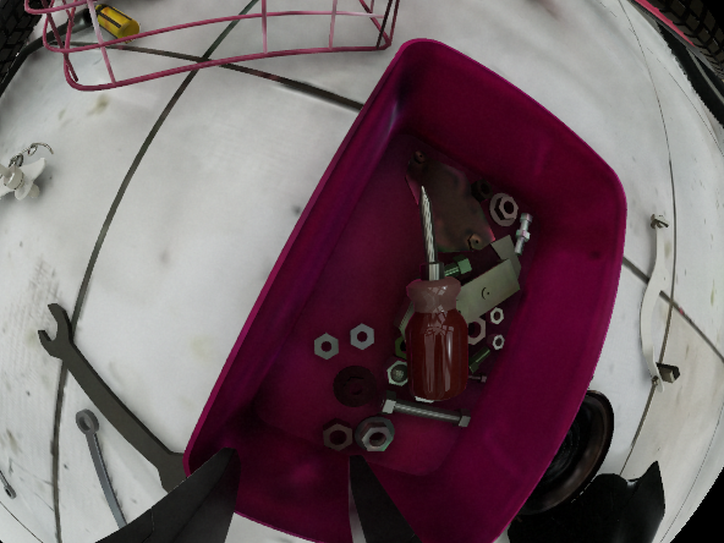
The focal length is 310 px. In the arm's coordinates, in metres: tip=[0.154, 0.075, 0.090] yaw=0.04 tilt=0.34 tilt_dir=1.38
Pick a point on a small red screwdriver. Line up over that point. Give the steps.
Small red screwdriver: pixel (429, 335)
Where the gripper would land: (300, 395)
Error right in the picture ≈ 0.054 m
Error up in the picture ≈ 0.036 m
Picture right, in the arm's axes = (cos(yaw), sin(yaw)) = (cos(0.04), sin(0.04)) = (0.999, 0.040)
Picture up, in the arm's axes = (-sin(yaw), cos(yaw)) = (-0.040, 0.999)
Move = error right × picture right + error up × picture up = 0.054 × (0.999, 0.040) + 0.036 × (-0.040, 0.999) = (0.053, 0.038) m
Goal = tip + move = (0.154, 0.075) + (0.053, 0.038) = (0.207, 0.113) m
Length of the move = √(0.053² + 0.038²) = 0.065 m
Lined up before moving (within 0.02 m)? 0.065 ≥ 0.02, so no
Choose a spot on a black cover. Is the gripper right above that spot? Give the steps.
Black cover: pixel (520, 539)
Where the gripper would land: (300, 395)
Error right in the picture ≈ 0.154 m
Error up in the picture ≈ -0.142 m
Picture right, in the arm's axes = (cos(yaw), sin(yaw)) = (cos(0.04), sin(0.04)) = (0.999, 0.040)
Picture up, in the arm's axes = (-sin(yaw), cos(yaw)) = (-0.040, 0.999)
Move = error right × picture right + error up × picture up = 0.154 × (0.999, 0.040) + (-0.142) × (-0.040, 0.999) = (0.160, -0.136) m
Goal = tip + move = (0.154, 0.075) + (0.160, -0.136) = (0.314, -0.061) m
Length of the move = √(0.160² + (-0.136)²) = 0.210 m
Lined up (within 0.02 m)? 0.210 ≥ 0.02, so no
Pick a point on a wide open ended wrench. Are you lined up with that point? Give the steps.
Wide open ended wrench: pixel (170, 475)
Where the gripper would land: (300, 395)
Error right in the picture ≈ -0.081 m
Error up in the picture ≈ -0.060 m
Picture right, in the arm's axes = (cos(yaw), sin(yaw)) = (cos(0.04), sin(0.04)) = (0.999, 0.040)
Picture up, in the arm's axes = (-sin(yaw), cos(yaw)) = (-0.040, 0.999)
Move = error right × picture right + error up × picture up = -0.081 × (0.999, 0.040) + (-0.060) × (-0.040, 0.999) = (-0.079, -0.063) m
Goal = tip + move = (0.154, 0.075) + (-0.079, -0.063) = (0.075, 0.012) m
Length of the move = √((-0.079)² + (-0.063)²) = 0.101 m
Lined up (within 0.02 m)? 0.101 ≥ 0.02, so no
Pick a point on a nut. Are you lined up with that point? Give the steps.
Nut: pixel (378, 423)
Where the gripper would land: (300, 395)
Error right in the picture ≈ 0.040 m
Error up in the picture ≈ -0.017 m
Picture right, in the arm's axes = (cos(yaw), sin(yaw)) = (cos(0.04), sin(0.04)) = (0.999, 0.040)
Picture up, in the arm's axes = (-sin(yaw), cos(yaw)) = (-0.040, 0.999)
Move = error right × picture right + error up × picture up = 0.040 × (0.999, 0.040) + (-0.017) × (-0.040, 0.999) = (0.041, -0.015) m
Goal = tip + move = (0.154, 0.075) + (0.041, -0.015) = (0.195, 0.060) m
Length of the move = √(0.041² + (-0.015)²) = 0.044 m
Lined up (within 0.02 m)? 0.044 ≥ 0.02, so no
